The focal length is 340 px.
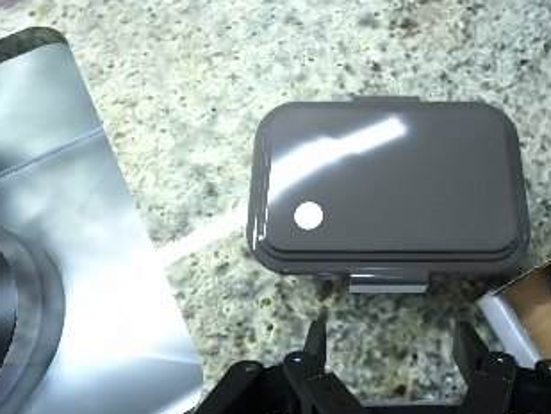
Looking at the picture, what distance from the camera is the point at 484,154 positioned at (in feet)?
0.638

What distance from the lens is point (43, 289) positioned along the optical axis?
463 mm

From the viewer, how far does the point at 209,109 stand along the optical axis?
1.141 feet

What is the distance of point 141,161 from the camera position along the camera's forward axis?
34.6cm

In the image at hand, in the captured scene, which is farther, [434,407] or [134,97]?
[134,97]

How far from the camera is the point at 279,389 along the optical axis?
0.132m

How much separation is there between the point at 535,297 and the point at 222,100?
0.323 metres

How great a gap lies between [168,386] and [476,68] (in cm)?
47.6

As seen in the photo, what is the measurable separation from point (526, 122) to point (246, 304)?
0.293m

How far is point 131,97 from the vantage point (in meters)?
0.372

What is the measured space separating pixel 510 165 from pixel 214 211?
9.24 inches

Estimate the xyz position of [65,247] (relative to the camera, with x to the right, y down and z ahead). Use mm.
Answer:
(-248, 55, 513)

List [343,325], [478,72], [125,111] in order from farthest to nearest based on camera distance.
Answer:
[125,111], [478,72], [343,325]

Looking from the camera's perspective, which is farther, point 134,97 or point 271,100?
point 134,97

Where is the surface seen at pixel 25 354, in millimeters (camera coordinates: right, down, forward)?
(-250, 161, 435)

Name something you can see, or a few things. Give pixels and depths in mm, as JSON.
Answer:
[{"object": "food container", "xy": [314, 209], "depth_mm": 210}]

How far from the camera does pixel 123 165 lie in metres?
0.349

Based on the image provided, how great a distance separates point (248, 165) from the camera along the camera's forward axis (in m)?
0.320
